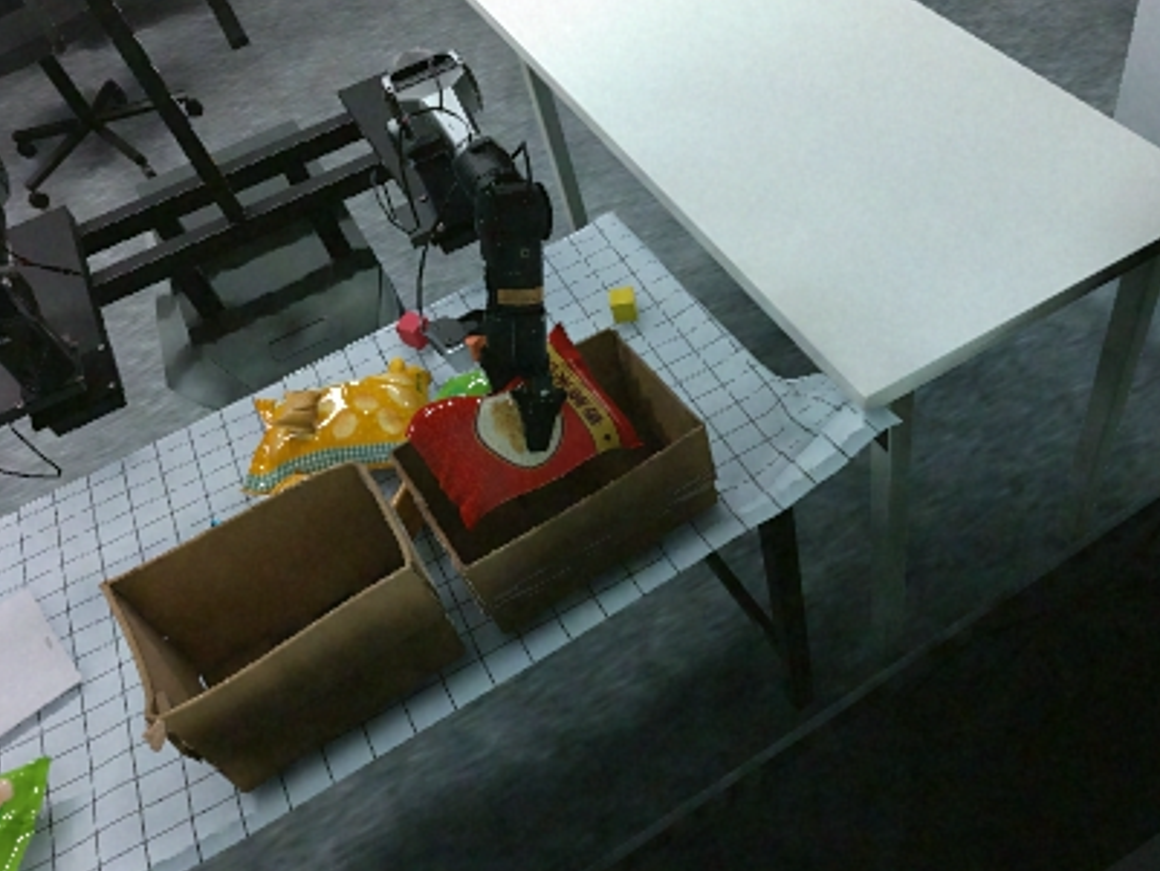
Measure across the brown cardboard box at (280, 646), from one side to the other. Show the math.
Physical size ≈ 26.0 cm
Edges: (217, 524), (330, 740)
Size in pixels = √((330 − 217)² + (740 − 524)²) = 244 px
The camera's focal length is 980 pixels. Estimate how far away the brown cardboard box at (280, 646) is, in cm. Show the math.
Depth = focal length × physical size / size in pixels = 980 × 26.0 / 244 = 104.4 cm
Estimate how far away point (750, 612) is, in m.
1.784
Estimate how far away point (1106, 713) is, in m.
1.750
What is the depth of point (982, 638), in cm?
185.7
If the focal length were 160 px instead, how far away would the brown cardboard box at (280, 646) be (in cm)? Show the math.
Depth = focal length × physical size / size in pixels = 160 × 26.0 / 244 = 17.0 cm
